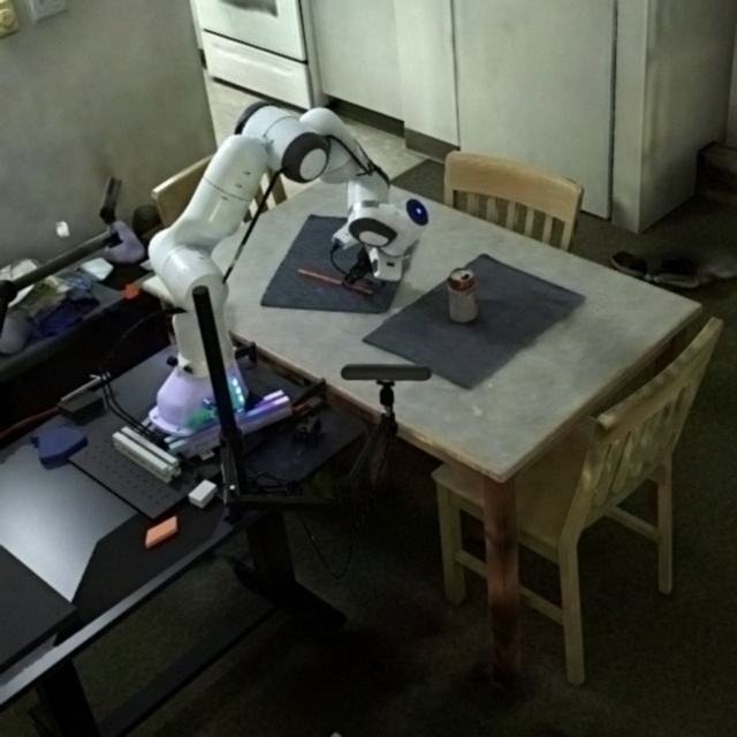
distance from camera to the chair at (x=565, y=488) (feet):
9.4
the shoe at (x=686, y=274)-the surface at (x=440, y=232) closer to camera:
surface at (x=440, y=232)
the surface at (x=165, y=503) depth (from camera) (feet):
8.3
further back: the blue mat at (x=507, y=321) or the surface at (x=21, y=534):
blue mat at (x=507, y=321)
